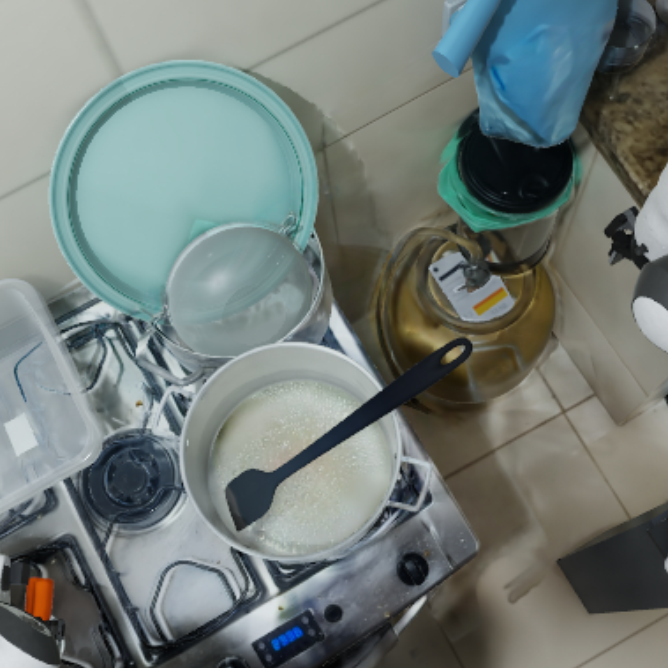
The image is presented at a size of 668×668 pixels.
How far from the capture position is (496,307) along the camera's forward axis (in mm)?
1904

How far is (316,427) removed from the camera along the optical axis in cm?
130.9

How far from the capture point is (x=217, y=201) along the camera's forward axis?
121.5 centimetres

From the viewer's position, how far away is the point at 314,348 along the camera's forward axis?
119.7cm

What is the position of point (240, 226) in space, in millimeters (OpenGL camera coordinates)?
(-123, 141, -1214)

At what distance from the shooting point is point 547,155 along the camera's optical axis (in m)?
1.639

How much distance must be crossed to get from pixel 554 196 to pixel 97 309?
80.5 centimetres

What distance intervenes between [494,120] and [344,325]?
372 mm

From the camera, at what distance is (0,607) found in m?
0.969

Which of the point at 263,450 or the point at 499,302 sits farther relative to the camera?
the point at 499,302

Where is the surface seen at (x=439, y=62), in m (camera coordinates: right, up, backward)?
(0.126, 0.324, -1.103)

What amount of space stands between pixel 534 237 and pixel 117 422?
855 mm

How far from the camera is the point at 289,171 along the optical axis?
123.3cm

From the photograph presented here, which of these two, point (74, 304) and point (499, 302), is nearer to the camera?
point (74, 304)

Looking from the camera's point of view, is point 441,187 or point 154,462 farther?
point 441,187

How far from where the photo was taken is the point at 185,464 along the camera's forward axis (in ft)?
3.814

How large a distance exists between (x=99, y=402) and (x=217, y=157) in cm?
43.9

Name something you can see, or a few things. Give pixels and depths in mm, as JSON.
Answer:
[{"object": "blue plastic bag", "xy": [536, 83], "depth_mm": 1248}, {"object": "round teal plastic tray", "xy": [141, 201], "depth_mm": 1181}]
